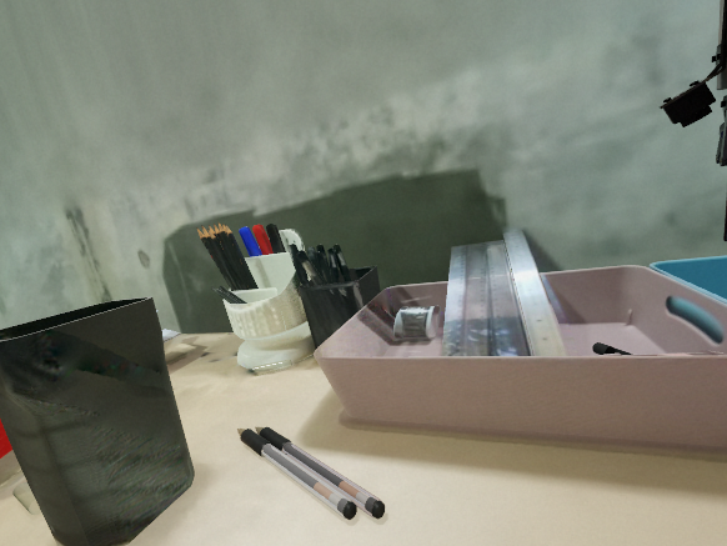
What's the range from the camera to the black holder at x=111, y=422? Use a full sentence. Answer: Along the camera's viewing axis, the black holder at x=111, y=422 is 19.2 centimeters out.
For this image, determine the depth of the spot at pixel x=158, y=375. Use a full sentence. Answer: The estimated depth of the spot at pixel x=158, y=375 from the camera is 21.7 centimeters.
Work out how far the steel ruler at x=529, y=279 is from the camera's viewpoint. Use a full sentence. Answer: The steel ruler at x=529, y=279 sits 37.8 centimeters from the camera.
